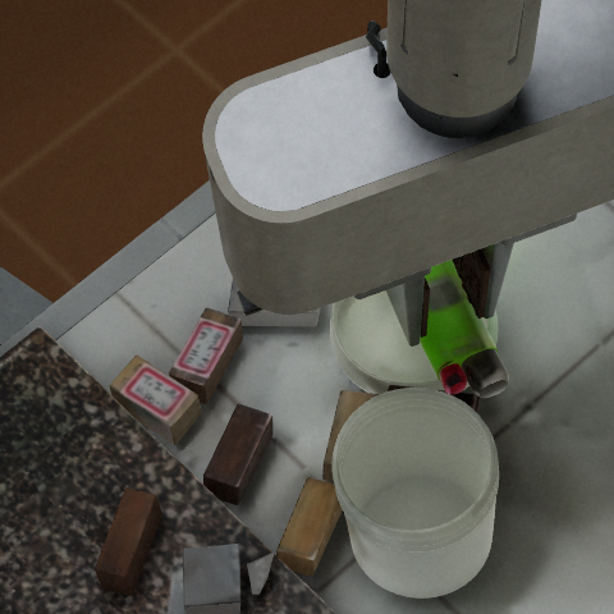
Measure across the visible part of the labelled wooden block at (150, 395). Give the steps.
True span ≈ 3.2 cm
Edge pixels: (119, 374), (192, 424)
Span in the image = √((192 − 119)² + (424 − 374)²) = 88 px
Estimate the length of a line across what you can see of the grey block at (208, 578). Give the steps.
True span ≈ 2.0 cm
Edge pixels: (183, 578), (240, 578)
Span in the image = 240 − 183 = 57 px
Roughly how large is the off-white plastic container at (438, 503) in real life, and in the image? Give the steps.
True span ≈ 7.5 cm
Edge pixels: (415, 387), (415, 597)
Span in the image = 597 − 387 = 210 px
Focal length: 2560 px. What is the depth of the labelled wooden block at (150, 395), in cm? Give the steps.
Distance from the camera = focal length × true span / span in the image = 2560 × 3.2 / 88 = 93.1 cm
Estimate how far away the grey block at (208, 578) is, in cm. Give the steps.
Distance from the camera = focal length × true span / span in the image = 2560 × 2.0 / 57 = 89.8 cm
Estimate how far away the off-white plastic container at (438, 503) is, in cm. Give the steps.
Distance from the camera = focal length × true span / span in the image = 2560 × 7.5 / 210 = 91.4 cm
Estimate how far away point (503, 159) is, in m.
0.753
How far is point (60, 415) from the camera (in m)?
0.925
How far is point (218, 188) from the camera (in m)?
0.742
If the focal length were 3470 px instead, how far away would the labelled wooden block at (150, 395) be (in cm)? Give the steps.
Distance from the camera = focal length × true span / span in the image = 3470 × 3.2 / 88 = 126.2 cm
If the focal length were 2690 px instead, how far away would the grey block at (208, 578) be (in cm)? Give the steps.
Distance from the camera = focal length × true span / span in the image = 2690 × 2.0 / 57 = 94.4 cm
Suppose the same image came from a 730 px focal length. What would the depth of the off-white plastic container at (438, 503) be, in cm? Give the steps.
Distance from the camera = focal length × true span / span in the image = 730 × 7.5 / 210 = 26.1 cm
